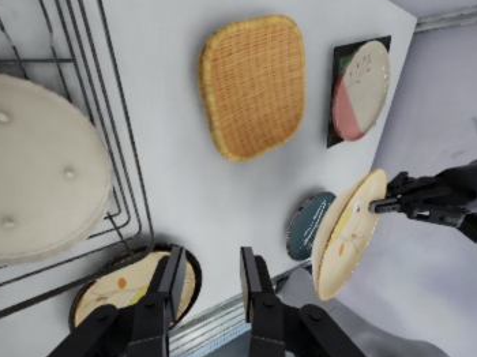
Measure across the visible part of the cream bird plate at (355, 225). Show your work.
True size ≈ 16.7 cm
Edge pixels: (315, 290), (376, 169)
Size in pixels = √((376 − 315)² + (290 − 169)²) = 136 px
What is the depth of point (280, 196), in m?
0.552
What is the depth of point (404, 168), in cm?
70.3
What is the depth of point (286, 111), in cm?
42.6
